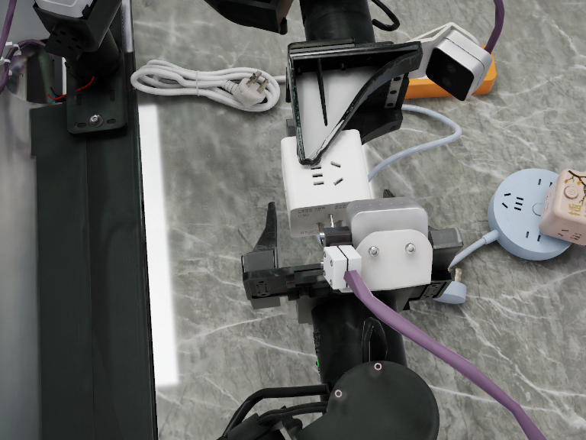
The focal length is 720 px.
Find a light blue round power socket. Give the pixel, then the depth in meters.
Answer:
[514, 227], 0.783 meters

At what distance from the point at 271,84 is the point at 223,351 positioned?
1.053 ft

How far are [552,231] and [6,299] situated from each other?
598mm

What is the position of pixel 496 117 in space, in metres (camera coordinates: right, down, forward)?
(0.245, -0.124, 0.864)

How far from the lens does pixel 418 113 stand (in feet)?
2.849

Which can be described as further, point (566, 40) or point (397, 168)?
point (566, 40)

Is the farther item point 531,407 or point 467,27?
point 467,27

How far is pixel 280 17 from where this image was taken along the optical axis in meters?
0.618

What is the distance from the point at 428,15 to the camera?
3.010 ft

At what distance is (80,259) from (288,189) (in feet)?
1.239

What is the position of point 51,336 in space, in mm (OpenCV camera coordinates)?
(-261, 126, 774)

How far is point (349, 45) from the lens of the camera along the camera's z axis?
52.7 centimetres

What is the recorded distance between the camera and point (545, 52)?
89.5 cm

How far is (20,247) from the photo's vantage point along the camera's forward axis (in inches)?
31.94

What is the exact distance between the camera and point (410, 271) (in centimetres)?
39.3

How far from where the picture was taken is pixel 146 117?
874 millimetres

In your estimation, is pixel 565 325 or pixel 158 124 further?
pixel 158 124

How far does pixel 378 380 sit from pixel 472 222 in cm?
48.2
